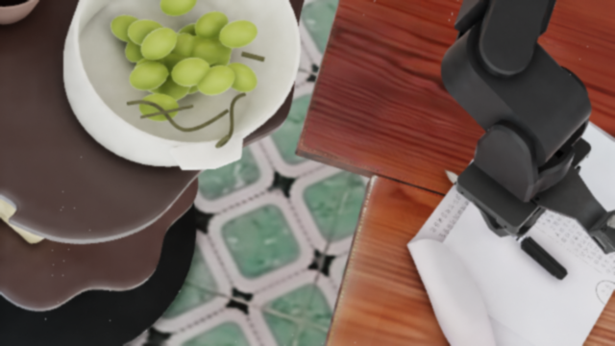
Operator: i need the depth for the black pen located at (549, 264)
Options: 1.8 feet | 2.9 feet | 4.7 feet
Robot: 4.7 feet
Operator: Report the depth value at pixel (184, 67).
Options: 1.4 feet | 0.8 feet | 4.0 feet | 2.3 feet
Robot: 4.0 feet
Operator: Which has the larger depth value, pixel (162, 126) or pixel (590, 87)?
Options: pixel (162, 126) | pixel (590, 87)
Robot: pixel (590, 87)
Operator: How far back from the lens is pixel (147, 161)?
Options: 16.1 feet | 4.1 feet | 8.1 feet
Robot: 4.1 feet
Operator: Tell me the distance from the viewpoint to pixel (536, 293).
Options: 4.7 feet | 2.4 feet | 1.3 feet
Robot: 4.7 feet
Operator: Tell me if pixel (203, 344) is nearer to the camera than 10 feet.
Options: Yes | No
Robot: Yes
